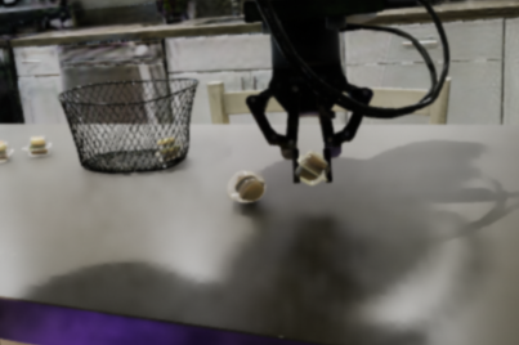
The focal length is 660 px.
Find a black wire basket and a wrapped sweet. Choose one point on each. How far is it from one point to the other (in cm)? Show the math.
Black wire basket: at (92, 166), depth ≈ 92.5 cm
Wrapped sweet: at (308, 171), depth ≈ 70.2 cm
Offset across the image ≈ 25.4 cm
Depth offset = 92.5 − 70.2 = 22.3 cm
Total distance = √(offset across the image² + depth offset²) = √(25.4² + 22.3²) = 33.8 cm
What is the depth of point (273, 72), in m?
0.727
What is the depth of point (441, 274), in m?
0.532
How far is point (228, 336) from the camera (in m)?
0.483
